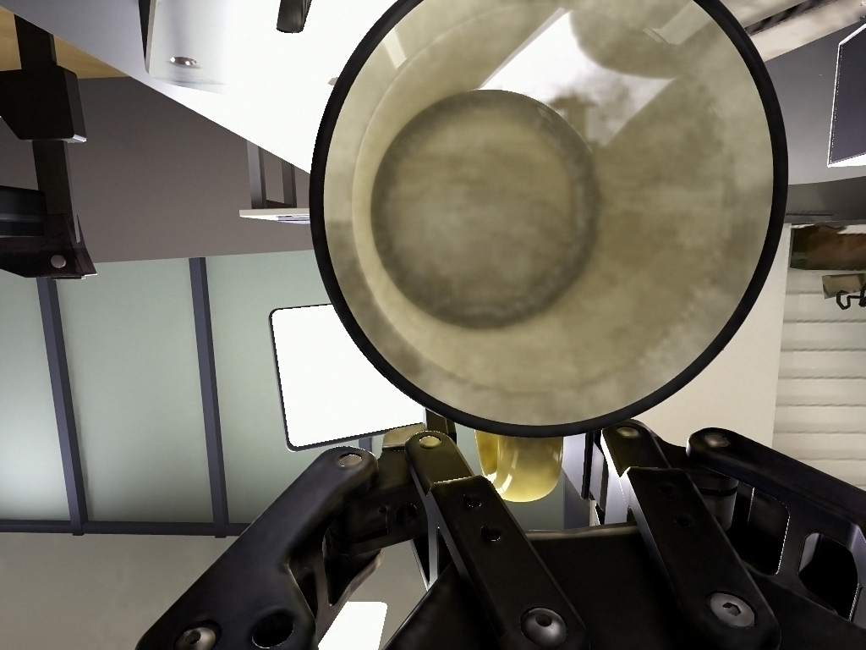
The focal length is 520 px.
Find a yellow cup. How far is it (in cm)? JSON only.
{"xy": [521, 147], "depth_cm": 17.6}
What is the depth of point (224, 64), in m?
0.151
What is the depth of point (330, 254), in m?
0.102
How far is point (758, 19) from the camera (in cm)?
12.7
